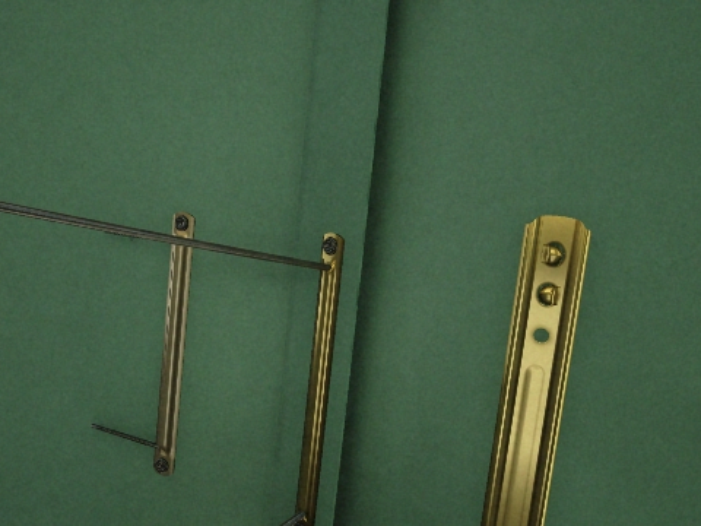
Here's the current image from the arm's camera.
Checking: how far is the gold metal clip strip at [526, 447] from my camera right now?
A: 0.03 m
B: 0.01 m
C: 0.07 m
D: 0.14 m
D: 0.14 m
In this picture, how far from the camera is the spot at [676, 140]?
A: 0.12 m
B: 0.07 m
A: 0.12 m
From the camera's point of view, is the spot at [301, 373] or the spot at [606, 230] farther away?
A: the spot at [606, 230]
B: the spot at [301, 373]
B: the spot at [301, 373]
